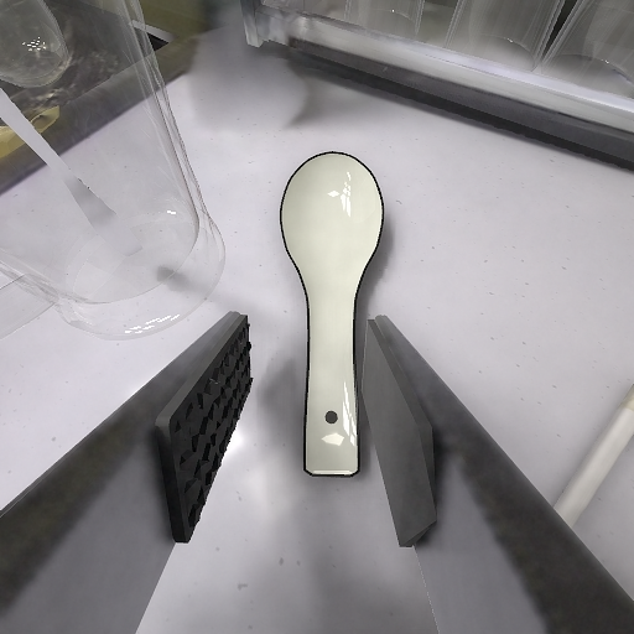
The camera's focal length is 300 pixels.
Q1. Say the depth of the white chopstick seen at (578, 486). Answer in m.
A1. 0.091 meters

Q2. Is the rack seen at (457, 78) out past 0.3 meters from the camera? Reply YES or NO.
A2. NO

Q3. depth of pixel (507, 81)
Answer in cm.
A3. 16.1 centimeters

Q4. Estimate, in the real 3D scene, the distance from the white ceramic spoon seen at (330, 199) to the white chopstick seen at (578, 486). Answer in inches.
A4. 5.4 inches

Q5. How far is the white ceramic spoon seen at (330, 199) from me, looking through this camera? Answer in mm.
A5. 139 millimeters

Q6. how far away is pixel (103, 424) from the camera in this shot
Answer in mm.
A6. 40 millimeters

